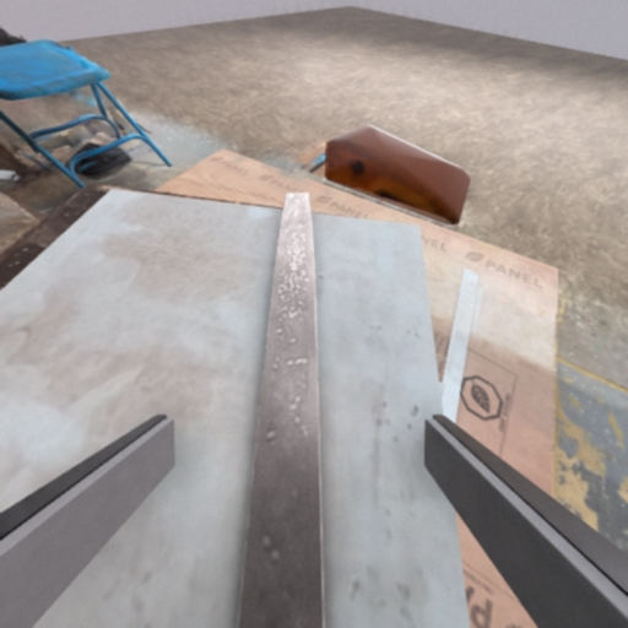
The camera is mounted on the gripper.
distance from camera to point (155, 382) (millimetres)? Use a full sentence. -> Point (155, 382) has a depth from the camera of 98 mm.
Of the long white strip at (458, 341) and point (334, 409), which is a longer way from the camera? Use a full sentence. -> Of the long white strip at (458, 341) and point (334, 409), the one farther from the camera is the long white strip at (458, 341).
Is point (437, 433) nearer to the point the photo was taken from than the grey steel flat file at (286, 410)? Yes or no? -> yes
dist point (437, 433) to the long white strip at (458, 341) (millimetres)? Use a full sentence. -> A straight line from point (437, 433) to the long white strip at (458, 341) would be 708 mm long.
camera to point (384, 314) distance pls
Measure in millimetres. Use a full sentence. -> The range from the camera to point (384, 314) is 117 mm.
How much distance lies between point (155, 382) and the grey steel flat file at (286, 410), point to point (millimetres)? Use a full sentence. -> Going straight from point (155, 382) to the grey steel flat file at (286, 410) covers 70 mm.
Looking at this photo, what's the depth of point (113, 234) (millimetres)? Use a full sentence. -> The camera sees point (113, 234) at a depth of 145 mm.
